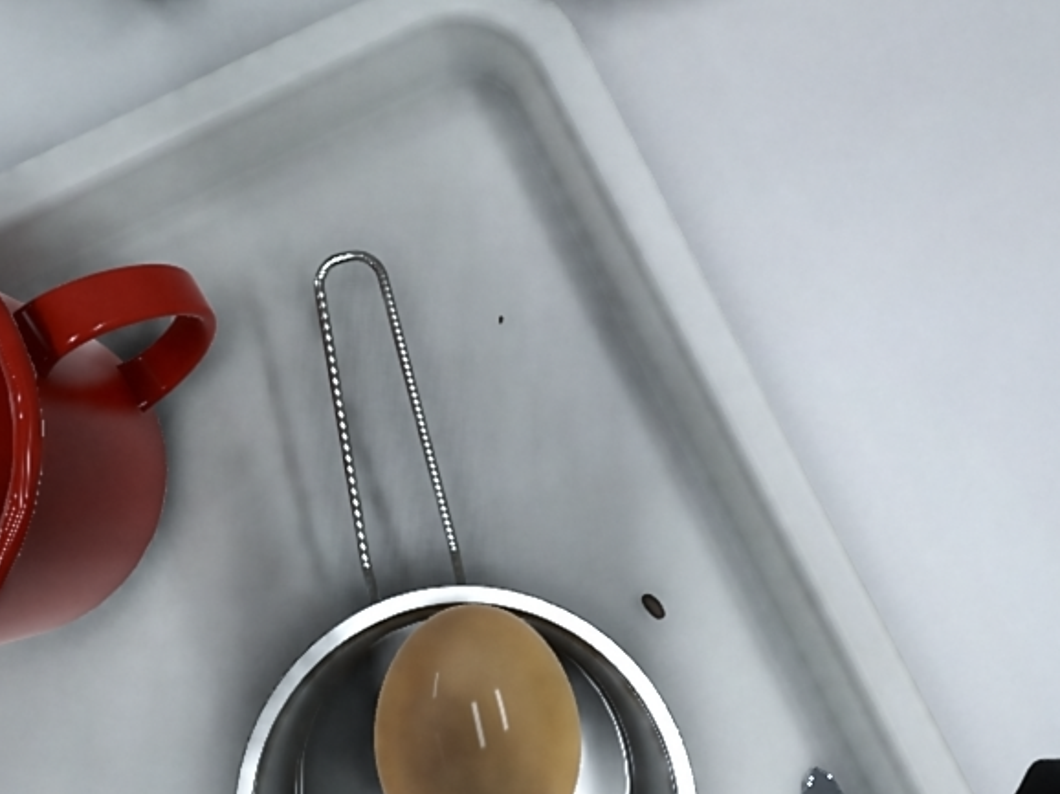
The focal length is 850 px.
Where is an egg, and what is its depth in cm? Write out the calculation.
Pixel: (514, 745)
Opposite edges: (374, 737), (580, 737)
Span in pixels = 580 - 374 = 206 px
Real span ≈ 4.3 cm
Depth = focal length * real span / span in pixels = 850 * 4.3 / 206 = 17.7 cm
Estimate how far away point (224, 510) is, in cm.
21.8
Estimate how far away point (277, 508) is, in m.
0.22
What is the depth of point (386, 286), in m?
0.18
